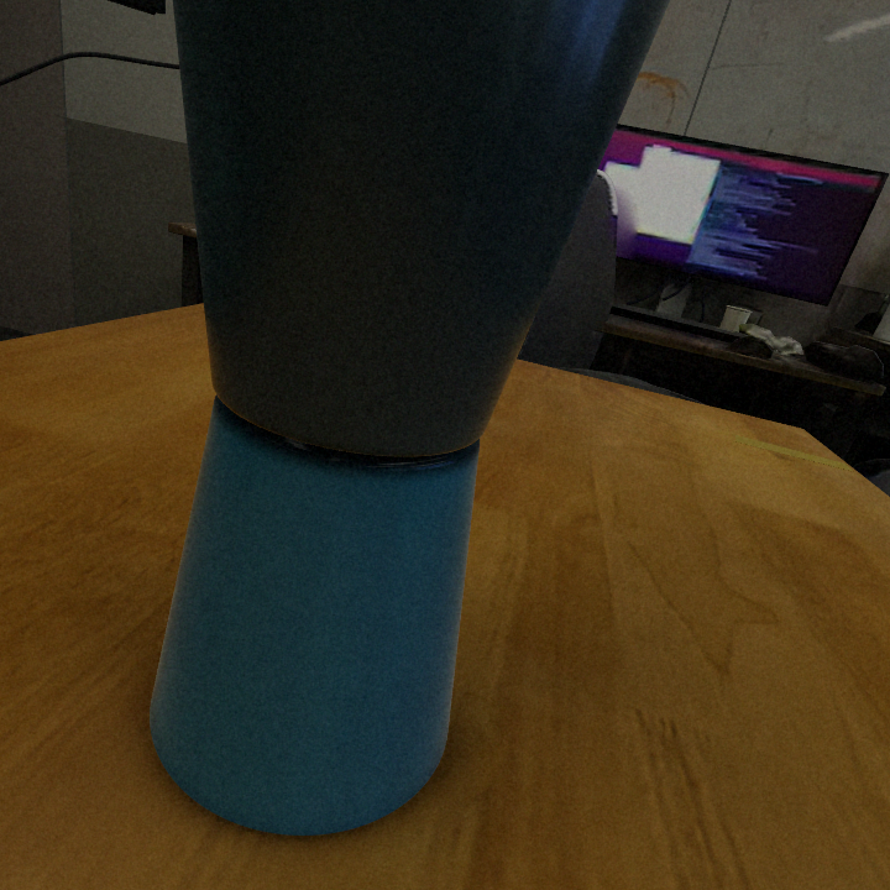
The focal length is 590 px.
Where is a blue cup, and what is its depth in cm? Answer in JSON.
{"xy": [364, 673], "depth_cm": 11.5}
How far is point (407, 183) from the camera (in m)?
0.07
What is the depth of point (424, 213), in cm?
7.7
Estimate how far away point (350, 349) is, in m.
0.09
